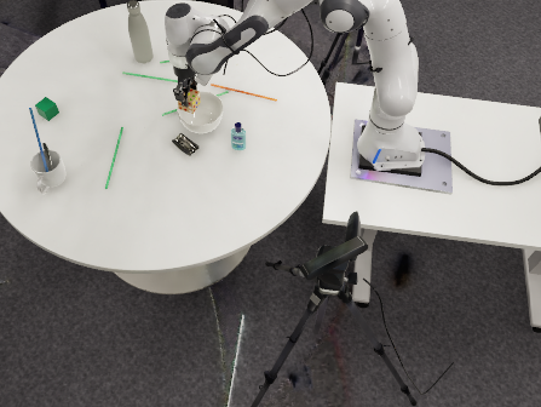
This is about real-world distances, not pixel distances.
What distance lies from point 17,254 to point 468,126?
1915 mm

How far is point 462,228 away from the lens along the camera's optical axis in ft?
6.030

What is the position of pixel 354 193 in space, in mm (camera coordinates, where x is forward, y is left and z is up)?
(1896, -269, 33)

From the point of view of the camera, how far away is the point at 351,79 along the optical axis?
3.159 m

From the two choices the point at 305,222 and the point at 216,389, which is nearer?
the point at 216,389

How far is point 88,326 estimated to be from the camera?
2401 millimetres

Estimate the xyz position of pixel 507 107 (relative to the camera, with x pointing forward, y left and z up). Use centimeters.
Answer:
(211.0, -85.6, 34.7)

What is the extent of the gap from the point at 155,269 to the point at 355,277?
1.930 feet

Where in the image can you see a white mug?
(45, 177)

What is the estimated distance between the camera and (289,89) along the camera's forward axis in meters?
2.123

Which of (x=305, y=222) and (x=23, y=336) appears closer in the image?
(x=23, y=336)

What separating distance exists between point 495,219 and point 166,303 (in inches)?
52.68

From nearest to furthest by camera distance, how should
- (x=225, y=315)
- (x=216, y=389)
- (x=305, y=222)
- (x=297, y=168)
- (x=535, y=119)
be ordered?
1. (x=297, y=168)
2. (x=535, y=119)
3. (x=216, y=389)
4. (x=225, y=315)
5. (x=305, y=222)

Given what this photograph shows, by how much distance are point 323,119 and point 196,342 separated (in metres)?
1.024

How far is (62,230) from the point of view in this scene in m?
1.793

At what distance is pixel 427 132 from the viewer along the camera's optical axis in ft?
6.626

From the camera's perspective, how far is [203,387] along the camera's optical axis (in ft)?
7.503

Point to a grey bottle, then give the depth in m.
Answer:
(138, 19), 2.007 m

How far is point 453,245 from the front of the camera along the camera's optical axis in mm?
2639
